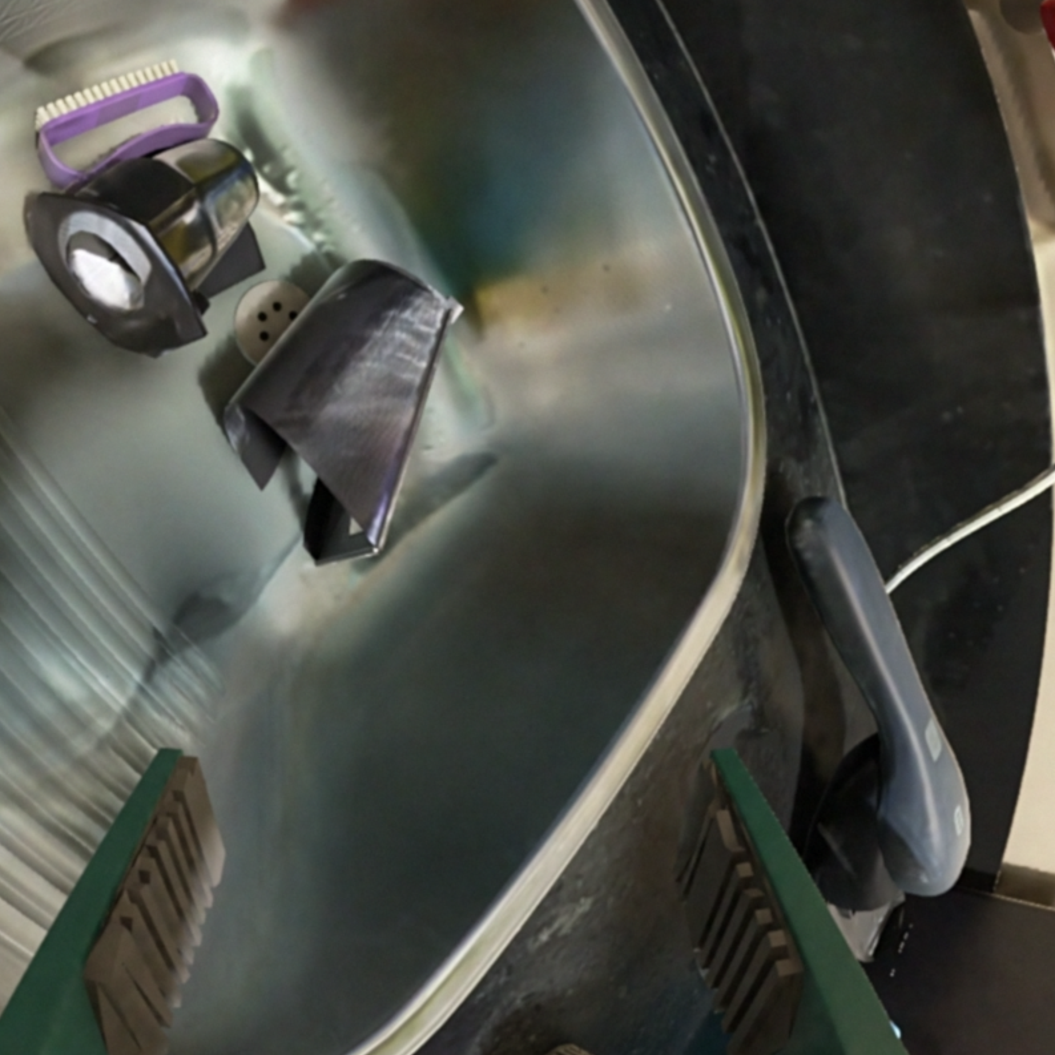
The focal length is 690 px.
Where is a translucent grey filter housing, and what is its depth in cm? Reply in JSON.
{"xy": [201, 196], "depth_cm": 26.1}
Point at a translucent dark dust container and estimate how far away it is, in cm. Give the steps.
Position in the image: (307, 389)
Opposite edges: (247, 379), (416, 435)
Span in the image = √((416 - 247)² + (435 - 379)²) = 178 px
True span ≈ 8.3 cm
Distance = focal length · true span / span in the image = 690 · 8.3 / 178 = 32.2 cm
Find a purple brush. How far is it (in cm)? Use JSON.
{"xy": [147, 84], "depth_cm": 27.5}
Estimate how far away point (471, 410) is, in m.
0.439
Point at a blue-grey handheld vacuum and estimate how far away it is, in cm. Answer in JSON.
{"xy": [907, 793], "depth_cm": 33.5}
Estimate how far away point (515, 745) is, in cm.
29.0
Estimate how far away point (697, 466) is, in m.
0.341
